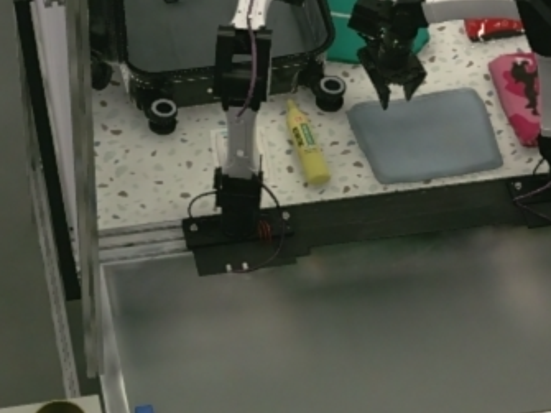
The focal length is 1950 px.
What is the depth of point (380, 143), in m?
3.693
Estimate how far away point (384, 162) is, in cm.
366.1
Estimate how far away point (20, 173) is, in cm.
476.0
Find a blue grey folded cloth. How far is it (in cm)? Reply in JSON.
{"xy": [428, 122], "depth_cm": 372.6}
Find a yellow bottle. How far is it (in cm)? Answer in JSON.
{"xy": [310, 153], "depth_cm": 365.0}
